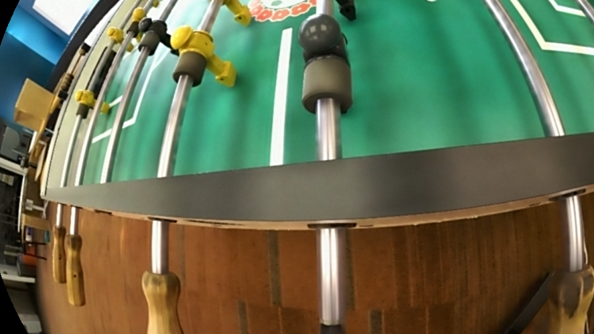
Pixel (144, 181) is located 6 inches from the end effector's fingertips.
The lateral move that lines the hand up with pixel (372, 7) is 2 inches right.
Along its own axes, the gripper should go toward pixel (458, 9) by 7 inches right and 12 inches up.
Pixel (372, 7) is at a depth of 11 inches.
